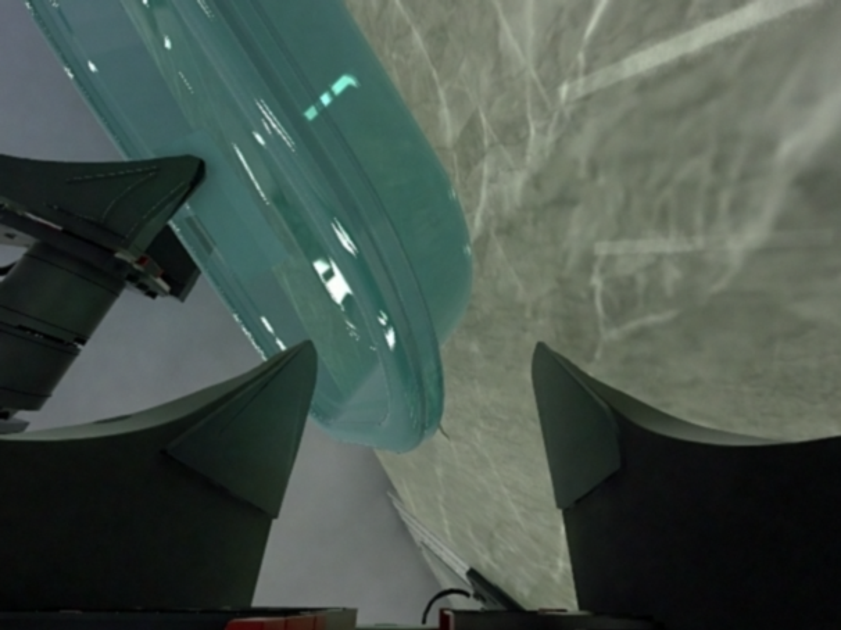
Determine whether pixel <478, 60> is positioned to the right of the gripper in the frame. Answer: Yes
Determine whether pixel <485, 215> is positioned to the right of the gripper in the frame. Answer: Yes
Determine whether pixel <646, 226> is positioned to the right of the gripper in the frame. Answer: Yes
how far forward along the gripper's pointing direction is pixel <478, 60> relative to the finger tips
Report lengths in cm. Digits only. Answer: 6.4
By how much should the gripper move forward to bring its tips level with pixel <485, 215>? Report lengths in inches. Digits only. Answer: 2.0
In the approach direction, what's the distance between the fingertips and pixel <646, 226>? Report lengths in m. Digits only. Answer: 0.011
